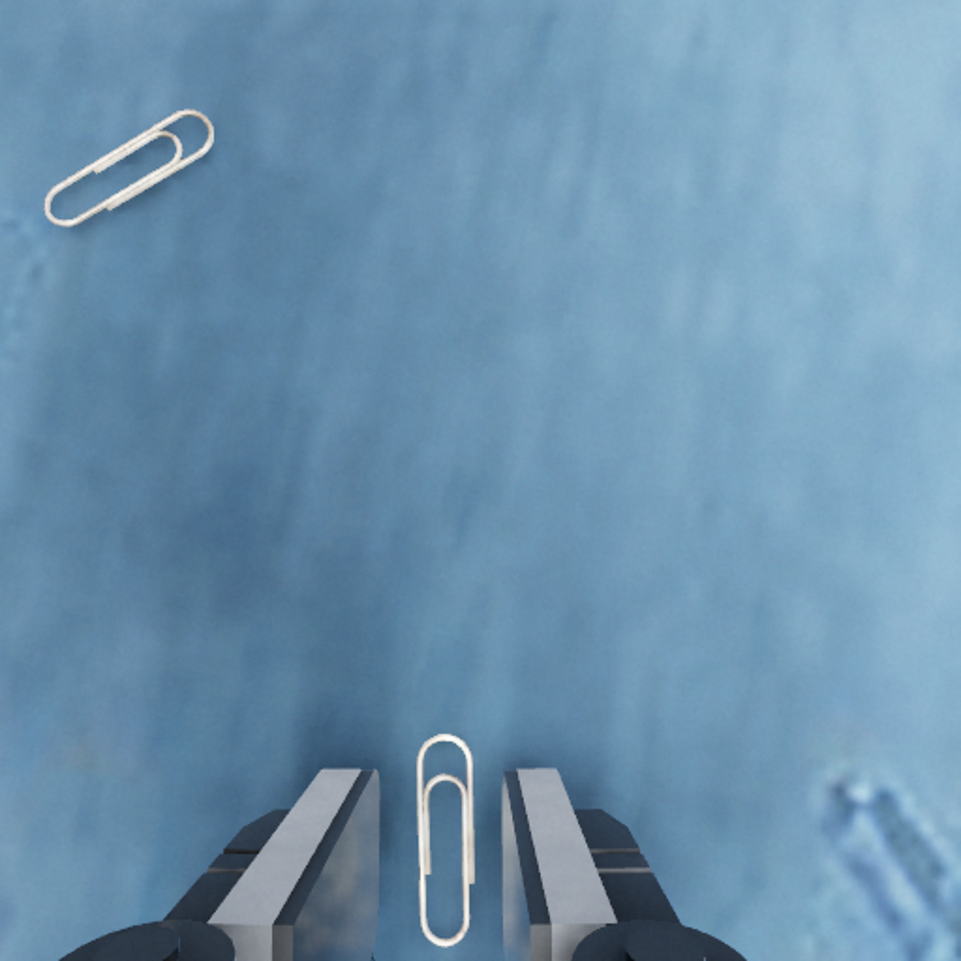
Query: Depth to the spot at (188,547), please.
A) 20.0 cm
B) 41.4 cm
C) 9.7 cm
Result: C) 9.7 cm
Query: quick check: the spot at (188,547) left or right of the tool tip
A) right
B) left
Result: B) left
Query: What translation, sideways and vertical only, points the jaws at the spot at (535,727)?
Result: Right: 1.3 cm / up: 1.3 cm
